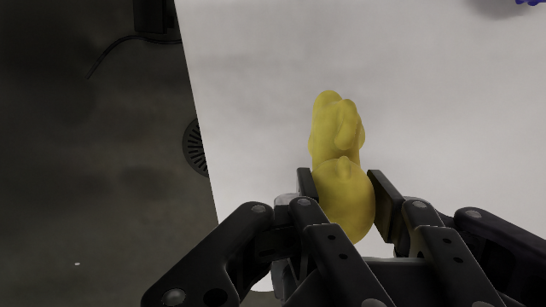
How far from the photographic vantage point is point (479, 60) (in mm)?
260

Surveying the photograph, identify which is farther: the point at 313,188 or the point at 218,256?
the point at 313,188

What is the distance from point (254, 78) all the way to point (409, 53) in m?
0.130

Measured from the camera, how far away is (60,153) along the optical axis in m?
0.941

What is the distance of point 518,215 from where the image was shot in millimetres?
315

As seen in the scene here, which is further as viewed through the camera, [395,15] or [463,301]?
[395,15]

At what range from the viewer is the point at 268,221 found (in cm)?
11.2

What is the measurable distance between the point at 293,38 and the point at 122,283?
117.7 cm

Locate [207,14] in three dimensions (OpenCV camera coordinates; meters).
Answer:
(-0.051, -0.109, 0.242)

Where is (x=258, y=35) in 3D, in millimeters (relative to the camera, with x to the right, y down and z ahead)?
(-12, -95, 249)

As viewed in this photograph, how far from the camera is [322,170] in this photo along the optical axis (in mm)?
153

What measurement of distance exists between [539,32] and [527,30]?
1.1 centimetres

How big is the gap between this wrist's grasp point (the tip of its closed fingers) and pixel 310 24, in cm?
14.2

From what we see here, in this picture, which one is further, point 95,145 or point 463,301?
point 95,145

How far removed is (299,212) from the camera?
11.5 centimetres

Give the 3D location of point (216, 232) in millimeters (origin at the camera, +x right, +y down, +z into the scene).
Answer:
(-19, 26, 102)

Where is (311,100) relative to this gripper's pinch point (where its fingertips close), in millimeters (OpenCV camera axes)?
(-1, -63, 98)

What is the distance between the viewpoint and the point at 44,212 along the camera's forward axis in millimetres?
1010

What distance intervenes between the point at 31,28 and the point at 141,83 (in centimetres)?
30.1

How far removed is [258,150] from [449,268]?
212 millimetres

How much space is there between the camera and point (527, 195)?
1.009 feet

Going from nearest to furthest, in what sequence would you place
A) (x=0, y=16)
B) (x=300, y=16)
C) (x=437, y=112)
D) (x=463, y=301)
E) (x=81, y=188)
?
(x=463, y=301) → (x=300, y=16) → (x=437, y=112) → (x=0, y=16) → (x=81, y=188)

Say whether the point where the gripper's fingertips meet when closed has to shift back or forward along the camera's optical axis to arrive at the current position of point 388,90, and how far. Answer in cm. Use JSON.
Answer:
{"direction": "forward", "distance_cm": 9.7}

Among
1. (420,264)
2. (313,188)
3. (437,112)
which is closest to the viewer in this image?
(420,264)

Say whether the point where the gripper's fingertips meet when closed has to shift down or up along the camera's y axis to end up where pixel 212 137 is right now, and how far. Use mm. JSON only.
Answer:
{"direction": "up", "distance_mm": 31}

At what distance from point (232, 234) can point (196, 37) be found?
0.195 m

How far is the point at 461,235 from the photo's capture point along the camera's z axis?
0.379 ft
